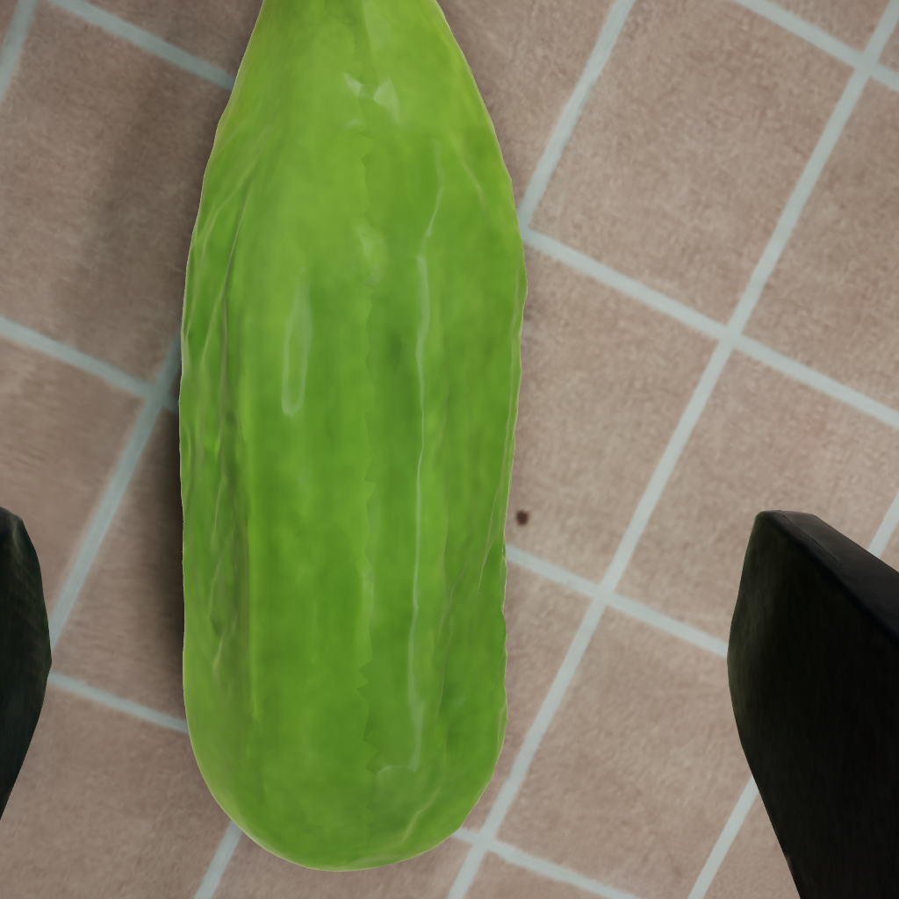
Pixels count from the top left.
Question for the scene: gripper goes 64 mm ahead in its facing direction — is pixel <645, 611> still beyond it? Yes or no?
no

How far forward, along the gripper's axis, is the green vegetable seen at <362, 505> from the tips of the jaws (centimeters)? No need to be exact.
approx. 1 cm

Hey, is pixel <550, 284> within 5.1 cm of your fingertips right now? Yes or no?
no

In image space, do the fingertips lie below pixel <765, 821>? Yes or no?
no

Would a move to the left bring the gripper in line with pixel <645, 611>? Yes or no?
no

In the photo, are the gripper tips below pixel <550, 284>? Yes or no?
yes

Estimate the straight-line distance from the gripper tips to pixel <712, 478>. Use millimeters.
approx. 74 mm

